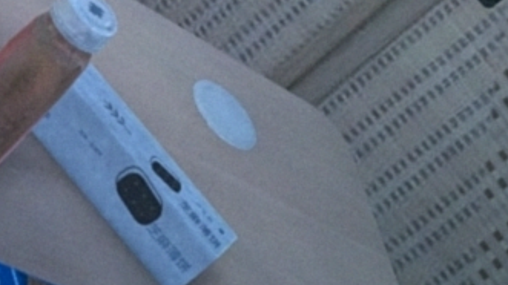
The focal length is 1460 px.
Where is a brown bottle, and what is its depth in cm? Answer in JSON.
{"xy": [42, 69], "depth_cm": 87.8}
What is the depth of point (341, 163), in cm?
140.2
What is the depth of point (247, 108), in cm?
133.3
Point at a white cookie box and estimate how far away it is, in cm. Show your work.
Position in the image: (98, 157)
Endpoints: (96, 208), (164, 151)
Size in the image = sqrt((164 - 96)**2 + (208 - 151)**2) = 89 px
True size ~ 6.3 cm
Distance = focal length * true size / size in the image = 1460 * 6.3 / 89 = 103.3 cm
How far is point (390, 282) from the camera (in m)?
1.307
